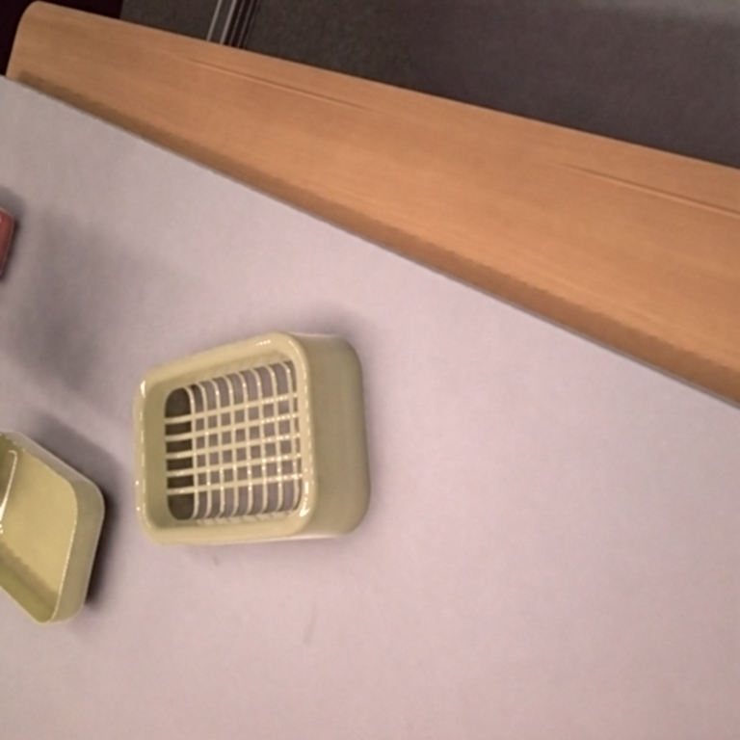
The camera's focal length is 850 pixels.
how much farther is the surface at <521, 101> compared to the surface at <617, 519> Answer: About 12.8 inches.
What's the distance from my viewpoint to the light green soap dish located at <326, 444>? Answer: About 13.5 inches.
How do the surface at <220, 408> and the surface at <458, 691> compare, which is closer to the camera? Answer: The surface at <458, 691>.
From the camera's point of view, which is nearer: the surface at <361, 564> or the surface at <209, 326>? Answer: The surface at <361, 564>.
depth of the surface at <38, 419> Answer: About 21.5 inches.
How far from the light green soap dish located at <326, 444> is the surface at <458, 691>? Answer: About 4.2 inches.
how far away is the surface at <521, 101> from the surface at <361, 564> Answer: About 15.3 inches.
